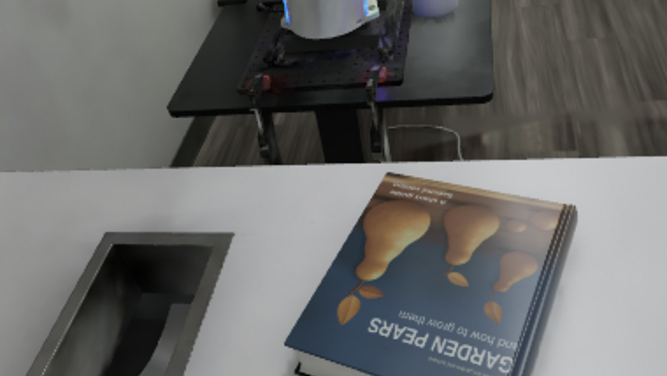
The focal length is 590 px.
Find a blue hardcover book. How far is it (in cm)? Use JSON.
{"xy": [457, 352], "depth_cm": 47.0}
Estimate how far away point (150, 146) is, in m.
1.962
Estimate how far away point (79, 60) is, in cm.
160.0
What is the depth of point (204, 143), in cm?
233.0
